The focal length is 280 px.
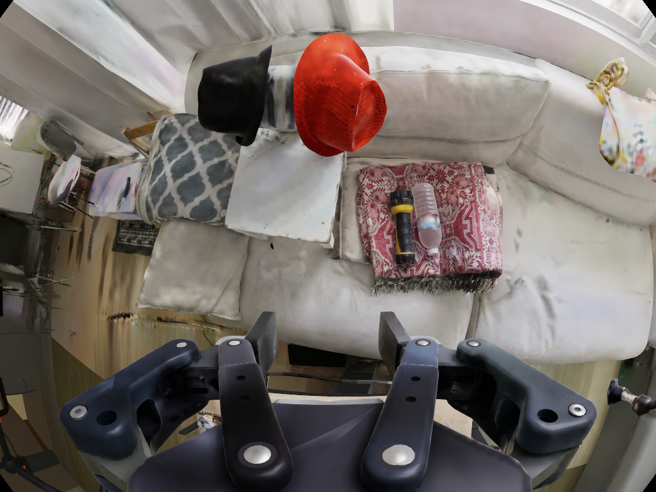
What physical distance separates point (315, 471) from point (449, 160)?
0.891m

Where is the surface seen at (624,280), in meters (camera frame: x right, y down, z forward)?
(1.142, 0.134, 0.605)

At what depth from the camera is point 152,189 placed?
73.3cm

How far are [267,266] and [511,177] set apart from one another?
883mm

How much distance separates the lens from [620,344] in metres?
0.567

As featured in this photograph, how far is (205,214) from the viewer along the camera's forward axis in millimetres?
754

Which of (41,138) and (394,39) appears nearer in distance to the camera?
(394,39)

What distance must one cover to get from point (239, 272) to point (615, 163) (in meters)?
1.145

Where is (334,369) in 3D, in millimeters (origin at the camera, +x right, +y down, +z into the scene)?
(30, 549, 1142)

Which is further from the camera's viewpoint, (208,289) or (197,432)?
(197,432)

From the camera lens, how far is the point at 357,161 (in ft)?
2.881

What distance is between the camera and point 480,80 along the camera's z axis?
499 millimetres

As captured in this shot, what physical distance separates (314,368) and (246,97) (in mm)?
1101

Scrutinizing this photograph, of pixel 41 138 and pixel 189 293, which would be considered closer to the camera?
pixel 189 293

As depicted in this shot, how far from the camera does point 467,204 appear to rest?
2.149 feet

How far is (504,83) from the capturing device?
47.9cm

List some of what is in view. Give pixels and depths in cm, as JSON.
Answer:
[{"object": "wooden chair", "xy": [132, 134], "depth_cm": 90.6}, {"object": "red hat", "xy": [342, 119], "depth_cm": 44.0}, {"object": "black hat", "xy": [236, 98], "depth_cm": 43.6}, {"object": "red patterned cloth", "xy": [464, 234], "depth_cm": 64.7}, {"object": "clear plastic bottle", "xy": [427, 206], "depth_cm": 69.5}, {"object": "beige cushion", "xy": [215, 261], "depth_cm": 82.7}]

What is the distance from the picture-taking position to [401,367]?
0.070 metres
